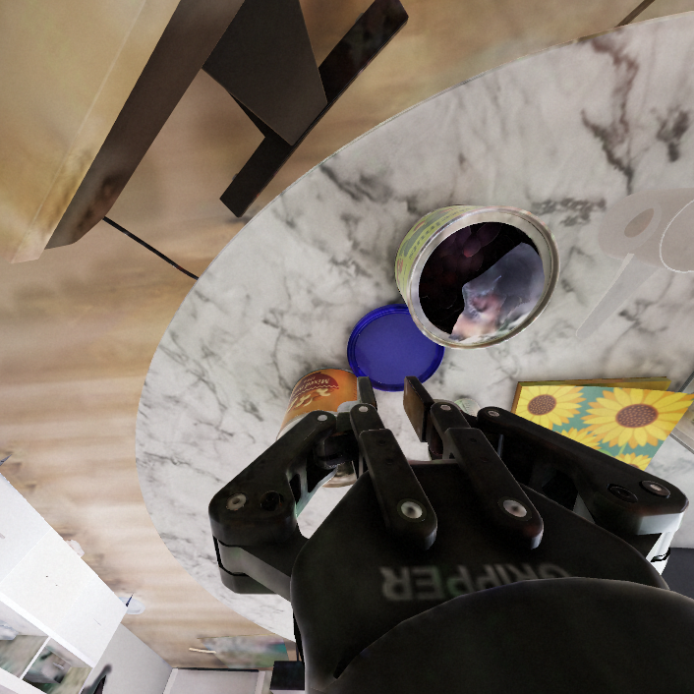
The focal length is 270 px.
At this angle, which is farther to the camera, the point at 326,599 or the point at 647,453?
the point at 647,453

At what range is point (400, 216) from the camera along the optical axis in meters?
0.199

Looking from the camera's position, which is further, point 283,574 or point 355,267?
point 355,267

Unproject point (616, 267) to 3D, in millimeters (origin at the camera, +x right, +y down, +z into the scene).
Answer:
(204, -61, 213)

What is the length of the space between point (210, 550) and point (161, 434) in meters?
0.243

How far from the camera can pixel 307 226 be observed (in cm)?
20.3

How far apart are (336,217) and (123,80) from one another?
19.1 cm

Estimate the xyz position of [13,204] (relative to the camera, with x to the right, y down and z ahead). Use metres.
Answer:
(-0.289, -0.123, 0.224)

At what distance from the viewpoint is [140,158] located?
0.908 ft

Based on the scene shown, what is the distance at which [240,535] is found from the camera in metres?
0.071

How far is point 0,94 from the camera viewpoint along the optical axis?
0.189 m

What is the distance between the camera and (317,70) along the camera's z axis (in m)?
0.484

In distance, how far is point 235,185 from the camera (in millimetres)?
749

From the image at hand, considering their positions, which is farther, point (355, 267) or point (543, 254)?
point (355, 267)

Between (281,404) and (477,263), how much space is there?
0.217 metres

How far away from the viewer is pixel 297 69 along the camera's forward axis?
1.409ft

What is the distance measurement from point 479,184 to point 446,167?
0.026 meters
